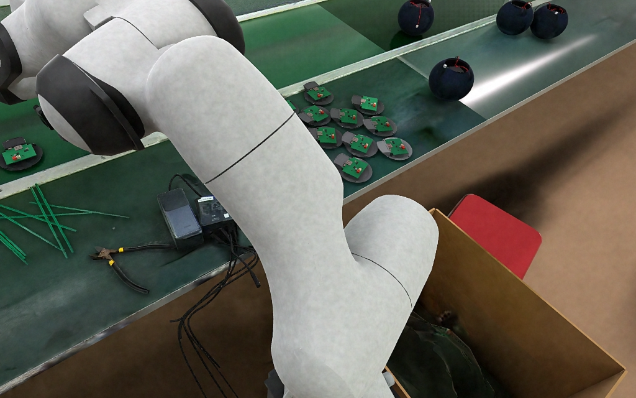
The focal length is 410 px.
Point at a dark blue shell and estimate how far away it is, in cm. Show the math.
Pixel: (422, 12)
Opposite edges: (397, 17), (434, 17)
Span in the image = 434 − 397 = 37 px
True span ≈ 13.2 cm
Depth = focal length × true span ÷ span in the image = 410 × 13.2 ÷ 37 = 146.3 cm
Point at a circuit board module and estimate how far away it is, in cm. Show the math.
Pixel: (316, 112)
Opposite edges: (300, 111), (330, 119)
Span in the image = √((330 − 300)² + (119 − 111)²) = 31 px
True span ≈ 8.9 cm
Depth = focal length × true span ÷ span in the image = 410 × 8.9 ÷ 31 = 117.7 cm
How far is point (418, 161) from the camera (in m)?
1.107
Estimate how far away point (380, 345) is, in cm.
36.6
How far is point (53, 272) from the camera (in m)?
0.770
